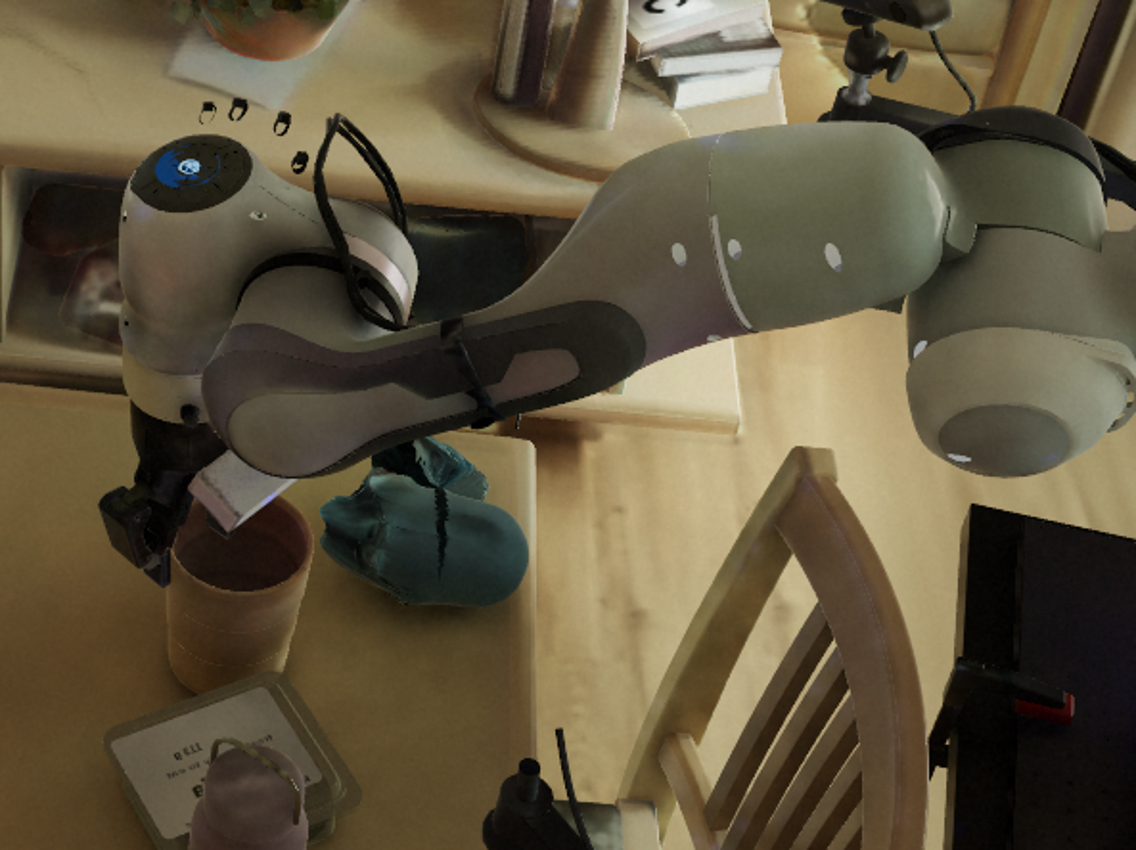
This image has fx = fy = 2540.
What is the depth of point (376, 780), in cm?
180.5
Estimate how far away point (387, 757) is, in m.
1.821
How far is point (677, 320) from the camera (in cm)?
138.5
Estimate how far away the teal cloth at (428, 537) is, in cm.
191.2
